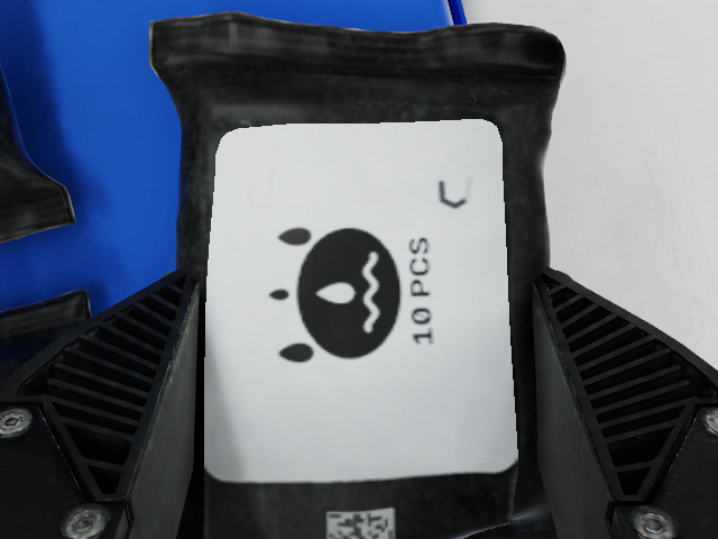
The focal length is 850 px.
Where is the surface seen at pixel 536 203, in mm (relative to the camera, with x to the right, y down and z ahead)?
(33, -12, 156)

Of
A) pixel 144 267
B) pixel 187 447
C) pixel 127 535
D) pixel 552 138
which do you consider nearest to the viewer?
pixel 127 535

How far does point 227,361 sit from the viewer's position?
148 millimetres

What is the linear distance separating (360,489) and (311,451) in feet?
0.034

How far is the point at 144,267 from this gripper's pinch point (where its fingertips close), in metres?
0.063

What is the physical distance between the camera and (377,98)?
15.9 cm

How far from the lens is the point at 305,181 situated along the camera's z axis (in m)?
0.153

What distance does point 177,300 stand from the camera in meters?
0.151

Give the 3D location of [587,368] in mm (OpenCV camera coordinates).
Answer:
(35, 15, 131)

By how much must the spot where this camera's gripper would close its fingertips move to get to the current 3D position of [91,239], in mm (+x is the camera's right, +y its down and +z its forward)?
(-66, -14, 33)

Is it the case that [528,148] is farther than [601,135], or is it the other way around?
[601,135]

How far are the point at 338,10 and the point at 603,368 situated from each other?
127 mm

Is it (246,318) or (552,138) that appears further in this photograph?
(552,138)

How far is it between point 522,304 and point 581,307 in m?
0.010

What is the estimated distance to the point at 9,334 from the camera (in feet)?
0.622

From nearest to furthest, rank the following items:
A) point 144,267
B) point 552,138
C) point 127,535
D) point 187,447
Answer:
point 127,535
point 187,447
point 144,267
point 552,138

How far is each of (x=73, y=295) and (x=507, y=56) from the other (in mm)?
110

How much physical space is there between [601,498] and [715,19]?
264 millimetres

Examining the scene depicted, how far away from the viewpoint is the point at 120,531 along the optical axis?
0.344 ft

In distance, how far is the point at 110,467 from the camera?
112mm

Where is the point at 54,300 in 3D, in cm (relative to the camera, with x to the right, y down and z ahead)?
(-7.0, 0.7, 19.4)

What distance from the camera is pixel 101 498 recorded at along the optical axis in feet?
0.354

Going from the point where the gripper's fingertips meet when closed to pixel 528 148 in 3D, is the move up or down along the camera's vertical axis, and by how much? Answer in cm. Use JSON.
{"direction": "up", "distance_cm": 2.9}

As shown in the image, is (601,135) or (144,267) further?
(601,135)

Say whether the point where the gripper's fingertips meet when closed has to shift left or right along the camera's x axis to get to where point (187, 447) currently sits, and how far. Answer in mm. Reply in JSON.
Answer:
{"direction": "left", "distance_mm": 30}

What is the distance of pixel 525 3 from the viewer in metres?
0.312
